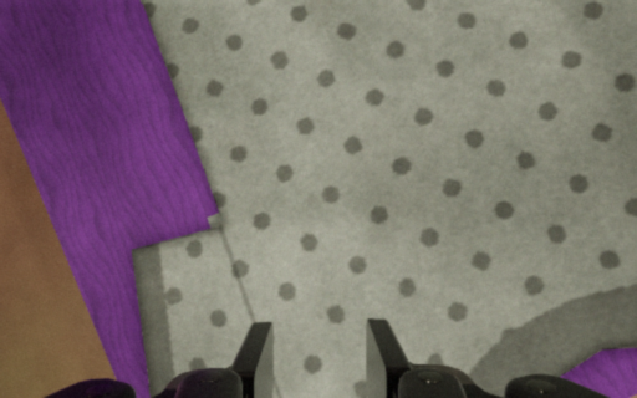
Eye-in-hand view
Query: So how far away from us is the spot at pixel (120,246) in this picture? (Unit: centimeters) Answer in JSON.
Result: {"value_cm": 23.4}
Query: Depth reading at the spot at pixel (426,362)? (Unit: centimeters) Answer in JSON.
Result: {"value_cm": 20.8}
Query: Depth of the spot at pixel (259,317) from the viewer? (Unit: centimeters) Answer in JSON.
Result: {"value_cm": 21.8}
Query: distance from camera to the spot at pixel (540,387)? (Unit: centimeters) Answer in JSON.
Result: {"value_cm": 7.9}
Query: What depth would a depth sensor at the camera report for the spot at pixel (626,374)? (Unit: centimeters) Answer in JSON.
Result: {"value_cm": 20.2}
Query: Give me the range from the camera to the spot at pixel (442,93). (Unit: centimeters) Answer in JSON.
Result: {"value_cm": 21.6}
